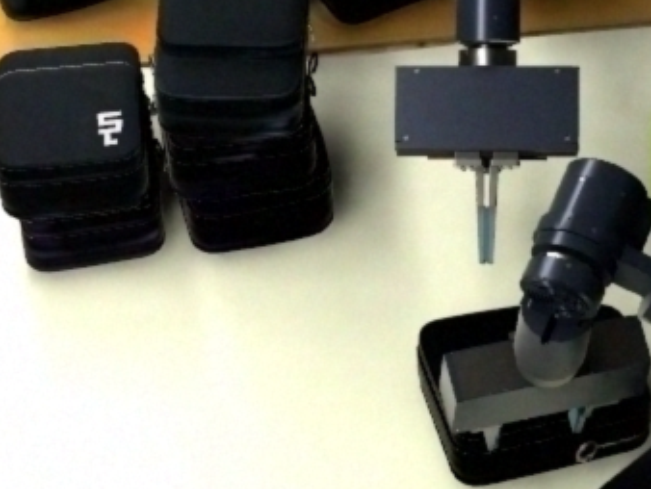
The case at (62, 251) lies at roughly 11 feet from the camera.
The estimated depth of point (540, 180) from the camera is 11 feet.
The real-world distance between the case at (62, 251) and point (492, 387) is approximately 2 feet.
From the viewpoint of this photo, point (449, 339) is 10 feet away.
